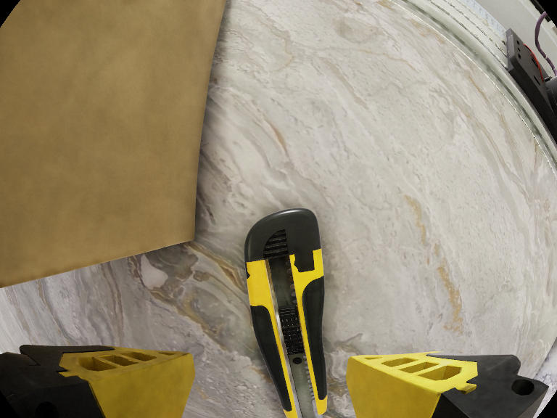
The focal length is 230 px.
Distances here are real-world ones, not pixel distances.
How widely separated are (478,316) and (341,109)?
192mm

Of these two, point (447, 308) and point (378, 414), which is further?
point (447, 308)

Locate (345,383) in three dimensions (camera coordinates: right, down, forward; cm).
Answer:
(4.6, 11.9, 12.0)

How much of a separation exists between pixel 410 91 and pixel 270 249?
0.140 meters

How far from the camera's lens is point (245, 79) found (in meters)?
0.126

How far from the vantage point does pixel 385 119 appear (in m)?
0.125

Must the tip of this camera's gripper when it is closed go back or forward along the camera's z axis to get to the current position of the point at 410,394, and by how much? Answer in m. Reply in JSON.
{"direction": "back", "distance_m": 0.046}

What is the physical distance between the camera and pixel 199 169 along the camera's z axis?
12.4 cm

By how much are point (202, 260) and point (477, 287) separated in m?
0.198

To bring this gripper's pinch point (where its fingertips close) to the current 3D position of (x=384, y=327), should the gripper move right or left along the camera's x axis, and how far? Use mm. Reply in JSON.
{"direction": "right", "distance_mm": 71}

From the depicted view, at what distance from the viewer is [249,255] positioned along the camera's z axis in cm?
10.6

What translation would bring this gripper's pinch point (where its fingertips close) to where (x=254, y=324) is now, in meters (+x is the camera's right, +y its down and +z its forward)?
(-0.008, -0.008, 0.028)

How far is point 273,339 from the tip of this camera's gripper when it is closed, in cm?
2.6

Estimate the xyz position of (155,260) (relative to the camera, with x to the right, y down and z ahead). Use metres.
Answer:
(-0.075, 0.031, 0.123)

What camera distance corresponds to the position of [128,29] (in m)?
0.043

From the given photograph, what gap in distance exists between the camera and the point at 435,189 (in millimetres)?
123

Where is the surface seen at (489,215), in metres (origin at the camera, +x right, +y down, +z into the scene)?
(0.161, 0.005, 0.123)

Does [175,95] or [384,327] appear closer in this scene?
[175,95]

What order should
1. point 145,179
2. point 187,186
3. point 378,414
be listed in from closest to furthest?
point 378,414
point 145,179
point 187,186

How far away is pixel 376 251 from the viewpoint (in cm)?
12.3

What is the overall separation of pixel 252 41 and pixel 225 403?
10.09 inches

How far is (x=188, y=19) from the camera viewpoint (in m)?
0.077

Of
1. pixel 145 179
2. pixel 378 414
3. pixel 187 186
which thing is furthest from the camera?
pixel 187 186

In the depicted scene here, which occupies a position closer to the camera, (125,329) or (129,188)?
(129,188)

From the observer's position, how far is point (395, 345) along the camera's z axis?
12.1cm

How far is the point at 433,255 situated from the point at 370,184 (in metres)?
0.064

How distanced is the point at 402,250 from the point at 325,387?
0.098m
